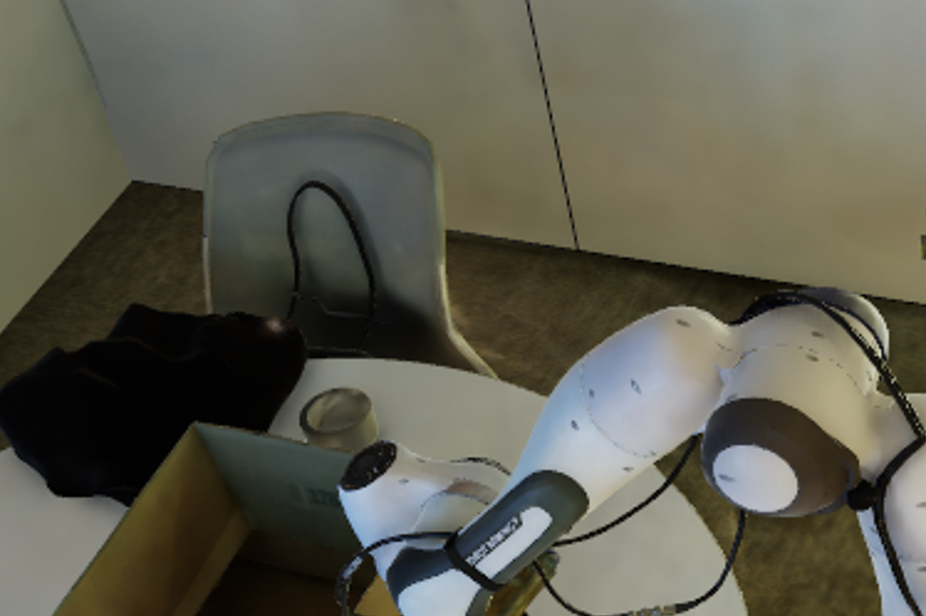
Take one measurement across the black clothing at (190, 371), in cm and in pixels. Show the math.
True span ≈ 43.6 cm
Edges: (24, 462), (287, 319)
Apparent span = √((287 − 24)² + (462 − 319)²) = 299 px
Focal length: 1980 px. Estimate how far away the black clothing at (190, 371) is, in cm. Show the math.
Distance from the camera = focal length × true span ÷ apparent span = 1980 × 43.6 ÷ 299 = 288.7 cm
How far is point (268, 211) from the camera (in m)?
3.09
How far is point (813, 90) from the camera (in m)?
3.52
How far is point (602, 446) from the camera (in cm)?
167.9
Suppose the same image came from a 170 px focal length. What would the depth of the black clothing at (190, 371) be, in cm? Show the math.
Distance from the camera = focal length × true span ÷ apparent span = 170 × 43.6 ÷ 299 = 24.8 cm
